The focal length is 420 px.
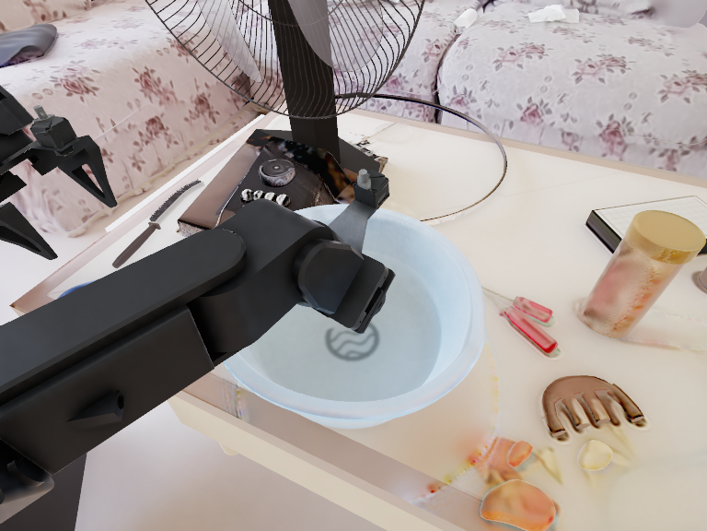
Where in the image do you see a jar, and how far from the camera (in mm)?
(613,304), 483 mm

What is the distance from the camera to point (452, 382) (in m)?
0.34

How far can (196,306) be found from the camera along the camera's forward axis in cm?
25.0

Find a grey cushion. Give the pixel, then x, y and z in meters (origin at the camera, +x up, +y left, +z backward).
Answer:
[11,46], at (0.638, 0.998, -1.219)

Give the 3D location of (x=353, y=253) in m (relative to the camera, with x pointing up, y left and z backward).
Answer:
(0.009, 0.000, -0.334)

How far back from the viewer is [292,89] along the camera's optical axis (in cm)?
63.2

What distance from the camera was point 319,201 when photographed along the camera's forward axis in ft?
2.06

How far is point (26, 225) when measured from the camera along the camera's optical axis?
43.4 cm

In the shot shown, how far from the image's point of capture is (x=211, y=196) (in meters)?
0.67

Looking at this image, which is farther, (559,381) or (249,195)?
(249,195)

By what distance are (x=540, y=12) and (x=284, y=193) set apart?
1459mm

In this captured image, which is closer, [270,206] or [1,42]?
[270,206]

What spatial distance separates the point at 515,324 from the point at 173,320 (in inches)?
16.50

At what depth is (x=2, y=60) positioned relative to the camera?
1.19 metres

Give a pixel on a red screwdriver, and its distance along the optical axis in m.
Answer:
(527,324), 0.508 m

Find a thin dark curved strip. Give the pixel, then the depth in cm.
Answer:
(459,214), 67.8 cm

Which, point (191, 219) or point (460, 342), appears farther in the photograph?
point (191, 219)

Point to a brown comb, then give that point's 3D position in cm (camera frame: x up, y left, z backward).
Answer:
(595, 388), at (-13.3, -26.2, -45.3)

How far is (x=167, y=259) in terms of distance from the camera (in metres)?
0.25

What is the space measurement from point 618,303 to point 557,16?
1.47 m

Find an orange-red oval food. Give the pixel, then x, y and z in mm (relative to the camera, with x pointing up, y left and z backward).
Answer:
(526, 510), at (-214, -151, -365)

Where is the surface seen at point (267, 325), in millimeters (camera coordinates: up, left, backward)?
(-42, 60, -293)

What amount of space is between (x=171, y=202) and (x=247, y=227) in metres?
0.48
